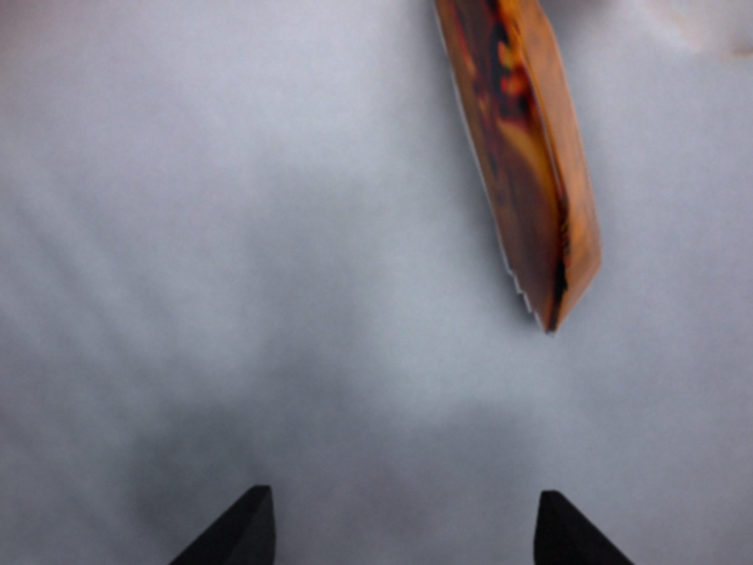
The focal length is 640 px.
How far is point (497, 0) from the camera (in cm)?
11.1
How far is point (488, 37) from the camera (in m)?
0.116
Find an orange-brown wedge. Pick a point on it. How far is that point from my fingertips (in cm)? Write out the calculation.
Where the fingertips would meet: pixel (406, 515), depth: about 10.9 cm
Orange-brown wedge: pixel (520, 182), depth: about 12.9 cm
Forward = object depth - fingertip depth = 12.9 - 10.9 = 2.0 cm
Right of the fingertips: about 2.3 cm
Down from the fingertips: about -6.0 cm
Total distance = sqrt(forward^2 + right^2 + down^2) = sqrt(2.0^2 + 2.3^2 + (-6.0)^2) = 6.7 cm
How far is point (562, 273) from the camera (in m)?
0.134
